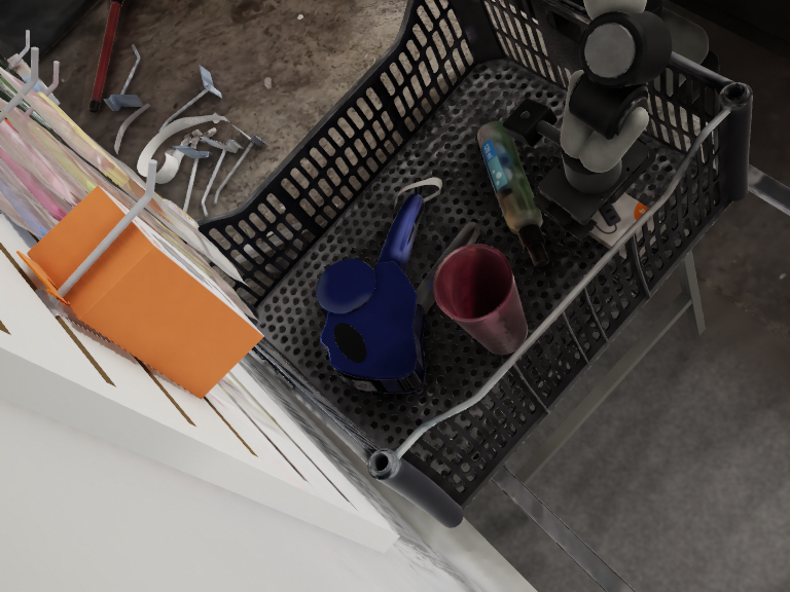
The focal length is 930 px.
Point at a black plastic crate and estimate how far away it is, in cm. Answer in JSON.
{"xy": [731, 176], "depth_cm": 95.3}
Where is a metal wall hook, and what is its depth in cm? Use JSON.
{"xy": [183, 148], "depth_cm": 125.1}
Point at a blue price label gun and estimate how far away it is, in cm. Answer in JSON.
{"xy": [359, 310], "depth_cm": 104.5}
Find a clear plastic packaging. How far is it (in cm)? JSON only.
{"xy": [79, 146], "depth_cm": 57.3}
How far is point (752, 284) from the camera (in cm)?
169.4
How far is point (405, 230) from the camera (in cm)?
108.9
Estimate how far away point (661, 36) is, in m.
0.795
